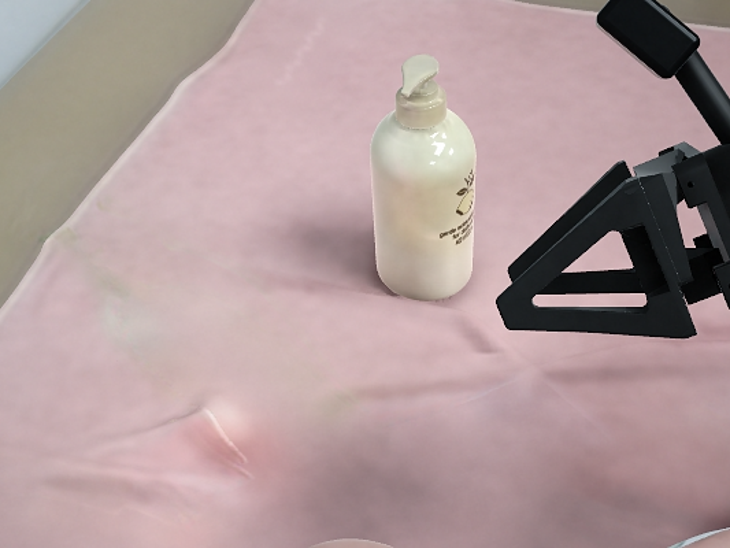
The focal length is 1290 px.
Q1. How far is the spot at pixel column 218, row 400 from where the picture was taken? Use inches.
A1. 32.6

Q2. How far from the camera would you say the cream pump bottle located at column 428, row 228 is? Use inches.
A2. 33.7

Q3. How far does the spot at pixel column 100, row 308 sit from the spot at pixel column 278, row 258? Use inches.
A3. 5.3

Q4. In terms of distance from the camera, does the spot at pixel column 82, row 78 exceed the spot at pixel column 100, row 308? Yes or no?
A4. Yes

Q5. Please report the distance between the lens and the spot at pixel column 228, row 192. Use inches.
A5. 39.8

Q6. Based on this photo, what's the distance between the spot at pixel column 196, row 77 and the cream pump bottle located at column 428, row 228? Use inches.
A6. 14.4

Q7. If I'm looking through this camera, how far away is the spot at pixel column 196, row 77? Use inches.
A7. 44.7

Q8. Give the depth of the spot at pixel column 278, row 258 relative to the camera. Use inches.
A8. 37.3

